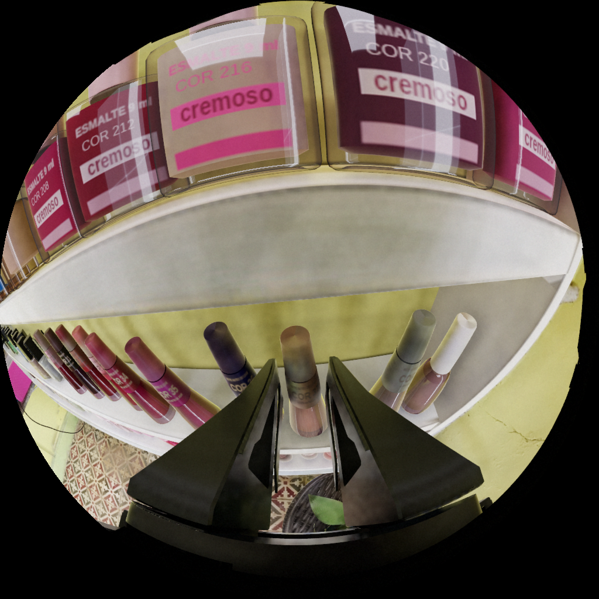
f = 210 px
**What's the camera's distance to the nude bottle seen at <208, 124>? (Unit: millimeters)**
26mm

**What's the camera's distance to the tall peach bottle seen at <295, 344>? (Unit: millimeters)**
67mm

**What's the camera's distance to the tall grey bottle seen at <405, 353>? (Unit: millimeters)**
78mm

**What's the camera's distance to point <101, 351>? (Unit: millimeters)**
79mm

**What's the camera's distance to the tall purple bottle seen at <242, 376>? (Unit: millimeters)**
87mm

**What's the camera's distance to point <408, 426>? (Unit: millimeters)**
41mm

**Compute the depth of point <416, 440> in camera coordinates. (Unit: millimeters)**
35mm

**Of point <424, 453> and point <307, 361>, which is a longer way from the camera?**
Point <307, 361>

